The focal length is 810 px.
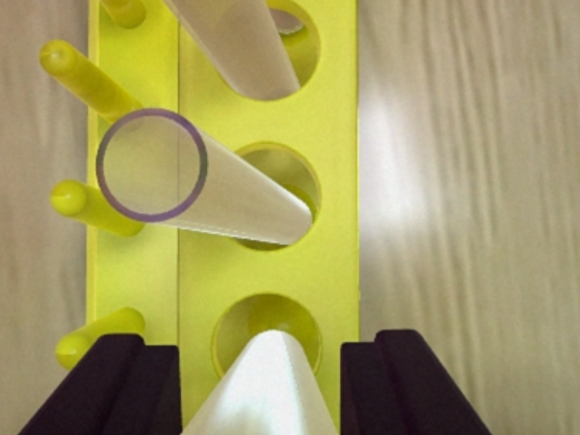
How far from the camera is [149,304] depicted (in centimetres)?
24.7

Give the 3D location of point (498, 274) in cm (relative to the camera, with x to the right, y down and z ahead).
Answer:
(6.7, 1.8, 25.8)

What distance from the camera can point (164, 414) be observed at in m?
0.062

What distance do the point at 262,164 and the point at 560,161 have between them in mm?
97

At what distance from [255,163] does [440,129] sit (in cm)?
6.1

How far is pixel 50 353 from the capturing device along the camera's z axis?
256 mm

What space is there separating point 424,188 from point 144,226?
0.293ft

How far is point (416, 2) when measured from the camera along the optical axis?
0.865 feet

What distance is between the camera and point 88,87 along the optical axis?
199 mm

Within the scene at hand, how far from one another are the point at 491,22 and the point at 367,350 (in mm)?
217

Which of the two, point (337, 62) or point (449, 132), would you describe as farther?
point (449, 132)

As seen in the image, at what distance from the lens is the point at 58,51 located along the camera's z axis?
18.1cm

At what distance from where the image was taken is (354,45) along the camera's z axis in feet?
0.574

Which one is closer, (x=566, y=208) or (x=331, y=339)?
(x=331, y=339)

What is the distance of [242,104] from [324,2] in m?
0.028

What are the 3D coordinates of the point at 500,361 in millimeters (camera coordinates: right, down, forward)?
(67, 46, 257)

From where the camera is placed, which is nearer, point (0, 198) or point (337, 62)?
point (337, 62)

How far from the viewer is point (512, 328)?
257mm

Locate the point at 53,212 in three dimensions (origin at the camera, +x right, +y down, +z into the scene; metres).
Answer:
(-0.075, -0.001, 0.259)

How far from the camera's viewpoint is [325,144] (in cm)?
17.4

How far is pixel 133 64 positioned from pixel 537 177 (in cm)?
13.3
